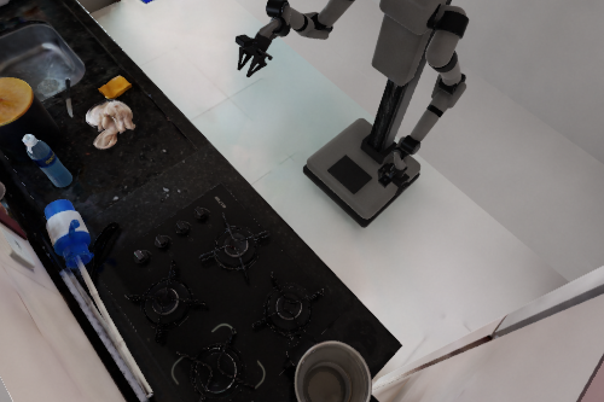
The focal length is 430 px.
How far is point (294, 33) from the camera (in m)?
3.144
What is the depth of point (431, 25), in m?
1.389
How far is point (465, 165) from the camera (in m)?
2.603
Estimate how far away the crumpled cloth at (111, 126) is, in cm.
153.0
